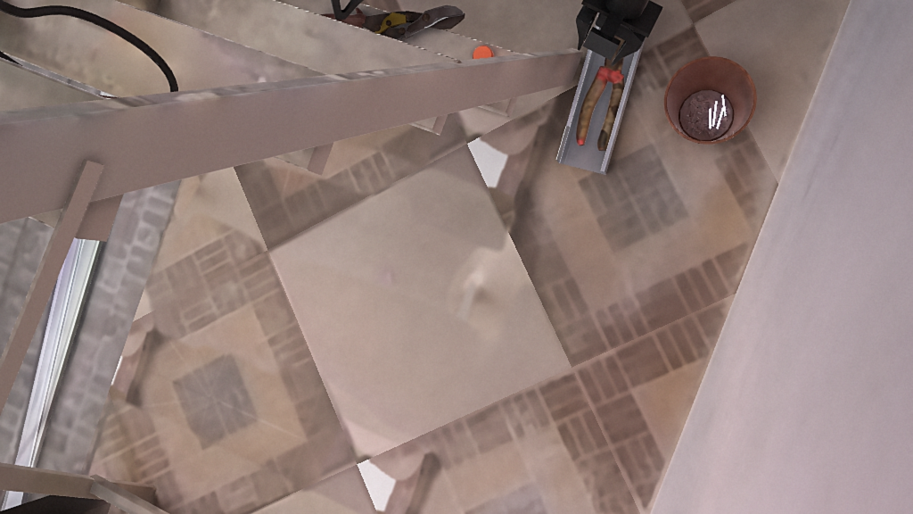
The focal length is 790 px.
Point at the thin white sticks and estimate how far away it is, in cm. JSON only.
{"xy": [710, 107], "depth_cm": 120.5}
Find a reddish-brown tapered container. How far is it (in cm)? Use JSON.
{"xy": [718, 79], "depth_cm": 118.1}
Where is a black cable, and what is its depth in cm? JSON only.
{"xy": [31, 13], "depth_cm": 52.6}
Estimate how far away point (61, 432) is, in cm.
150.0
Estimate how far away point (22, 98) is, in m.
0.474
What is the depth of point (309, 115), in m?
0.618
